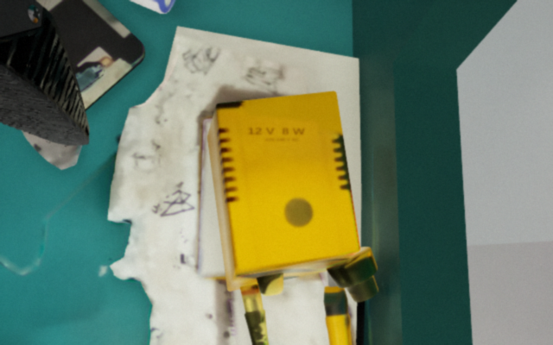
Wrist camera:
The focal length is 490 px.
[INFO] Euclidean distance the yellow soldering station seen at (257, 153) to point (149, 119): 7.2 centimetres.
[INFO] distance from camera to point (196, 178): 25.9 centimetres.
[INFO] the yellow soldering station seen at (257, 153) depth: 22.0 centimetres.
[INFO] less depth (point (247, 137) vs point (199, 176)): Point (247, 137).
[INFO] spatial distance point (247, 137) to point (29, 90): 10.3 centimetres.
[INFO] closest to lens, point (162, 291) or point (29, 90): Point (29, 90).
